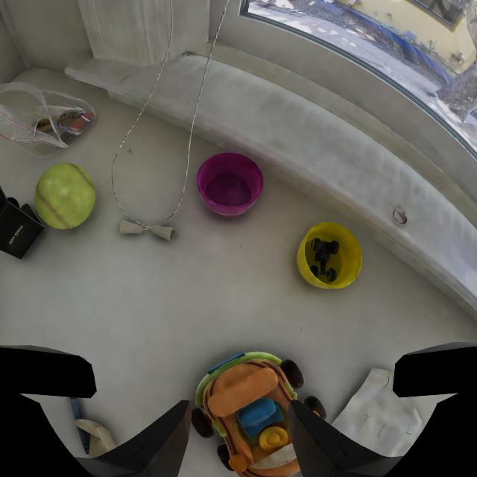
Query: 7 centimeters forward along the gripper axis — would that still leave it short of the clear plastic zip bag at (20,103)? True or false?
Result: true
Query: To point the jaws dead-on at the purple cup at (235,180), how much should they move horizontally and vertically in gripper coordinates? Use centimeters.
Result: left: 0.3 centimeters, up: 13.6 centimeters
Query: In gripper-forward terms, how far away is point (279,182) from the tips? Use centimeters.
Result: roughly 16.1 centimeters
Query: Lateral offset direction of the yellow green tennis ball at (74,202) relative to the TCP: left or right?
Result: left
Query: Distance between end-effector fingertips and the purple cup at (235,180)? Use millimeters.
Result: roughly 203 millimeters
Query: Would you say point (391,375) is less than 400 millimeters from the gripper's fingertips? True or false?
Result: true
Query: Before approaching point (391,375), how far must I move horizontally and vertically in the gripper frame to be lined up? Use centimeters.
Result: right: 15.9 centimeters, down: 6.3 centimeters
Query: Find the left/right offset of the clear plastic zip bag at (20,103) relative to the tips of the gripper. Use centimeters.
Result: left: 29.0 centimeters
